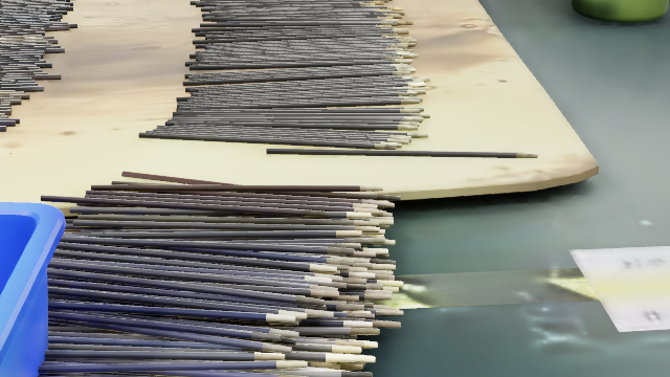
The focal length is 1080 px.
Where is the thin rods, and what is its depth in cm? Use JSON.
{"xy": [4, 96], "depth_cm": 61.0}
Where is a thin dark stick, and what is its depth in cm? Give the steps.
Pixel: (515, 153)
Opposite edges: (266, 151), (538, 155)
Size in pixels = sqrt((538 - 266)**2 + (155 - 151)**2) = 272 px
Actual size ~ 13.3 cm
Distance from the camera = focal length * actual size / size in pixels = 1080 * 13.3 / 272 = 52.8 cm
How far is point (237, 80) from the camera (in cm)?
62.9
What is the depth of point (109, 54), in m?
0.684
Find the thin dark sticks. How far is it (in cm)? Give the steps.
Pixel: (263, 202)
Opposite edges: (91, 188), (388, 201)
Size in pixels = sqrt((388 - 91)**2 + (201 - 188)**2) = 297 px
Actual size ~ 13.5 cm
Distance from the camera = focal length * actual size / size in pixels = 1080 * 13.5 / 297 = 49.1 cm
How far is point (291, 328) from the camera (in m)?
0.397
